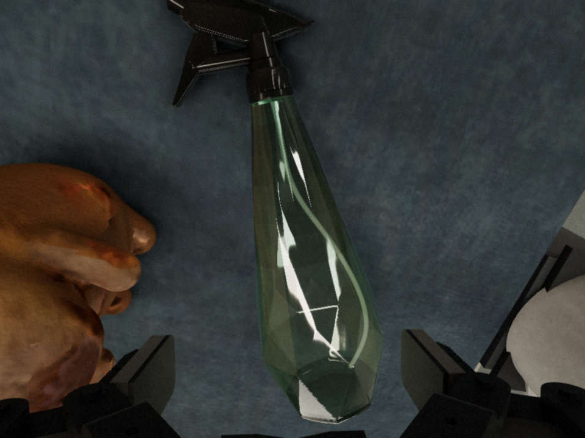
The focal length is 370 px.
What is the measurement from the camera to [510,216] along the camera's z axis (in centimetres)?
32.7

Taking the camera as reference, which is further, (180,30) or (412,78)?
(412,78)

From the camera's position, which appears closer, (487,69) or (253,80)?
(253,80)

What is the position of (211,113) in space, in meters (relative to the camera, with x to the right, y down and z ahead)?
(-0.059, -0.078, 0.275)

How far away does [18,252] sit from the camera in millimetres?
192

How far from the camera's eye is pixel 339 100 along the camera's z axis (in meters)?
0.278

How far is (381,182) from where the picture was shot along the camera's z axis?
1.001 feet

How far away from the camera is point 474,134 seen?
0.295m

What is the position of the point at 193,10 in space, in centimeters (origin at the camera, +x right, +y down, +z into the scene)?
(-6.2, -13.1, 23.4)

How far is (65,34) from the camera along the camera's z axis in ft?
0.818

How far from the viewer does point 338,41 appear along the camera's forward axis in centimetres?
26.2

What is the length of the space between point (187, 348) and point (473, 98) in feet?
1.082

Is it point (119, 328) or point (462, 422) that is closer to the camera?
point (462, 422)

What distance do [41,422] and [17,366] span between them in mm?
99

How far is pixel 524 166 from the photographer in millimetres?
309

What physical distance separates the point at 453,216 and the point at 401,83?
0.406 ft

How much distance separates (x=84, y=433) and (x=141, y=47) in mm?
248

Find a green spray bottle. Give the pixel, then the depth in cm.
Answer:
[293, 269], 24.6 cm
